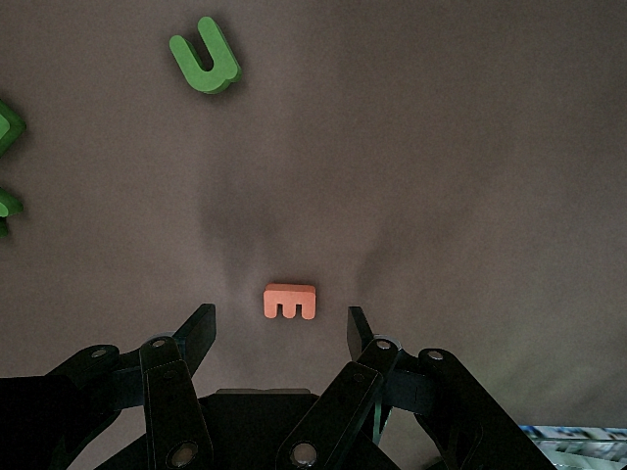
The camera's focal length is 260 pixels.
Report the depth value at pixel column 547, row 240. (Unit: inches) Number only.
6

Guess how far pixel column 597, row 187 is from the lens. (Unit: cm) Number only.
14

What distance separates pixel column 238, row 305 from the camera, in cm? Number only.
17

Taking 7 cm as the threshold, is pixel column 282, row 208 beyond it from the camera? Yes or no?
Yes

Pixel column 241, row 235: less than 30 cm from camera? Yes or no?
Yes

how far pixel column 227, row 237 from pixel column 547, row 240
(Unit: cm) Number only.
19

